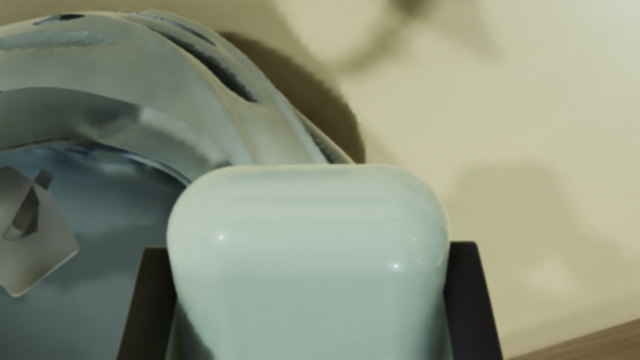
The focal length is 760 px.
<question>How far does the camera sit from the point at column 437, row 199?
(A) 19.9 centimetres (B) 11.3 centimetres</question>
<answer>B</answer>
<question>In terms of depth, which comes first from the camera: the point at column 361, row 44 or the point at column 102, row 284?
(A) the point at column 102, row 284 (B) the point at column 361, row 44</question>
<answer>B</answer>
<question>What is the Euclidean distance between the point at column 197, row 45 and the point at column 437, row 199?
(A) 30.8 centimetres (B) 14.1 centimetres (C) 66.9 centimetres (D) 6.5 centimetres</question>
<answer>B</answer>
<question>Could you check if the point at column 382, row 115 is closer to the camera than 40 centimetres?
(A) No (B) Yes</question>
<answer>B</answer>
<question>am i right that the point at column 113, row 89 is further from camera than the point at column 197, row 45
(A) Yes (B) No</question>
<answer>B</answer>
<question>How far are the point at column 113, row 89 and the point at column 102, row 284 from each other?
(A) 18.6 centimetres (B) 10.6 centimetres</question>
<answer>A</answer>
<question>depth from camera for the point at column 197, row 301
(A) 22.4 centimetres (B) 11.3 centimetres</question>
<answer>B</answer>
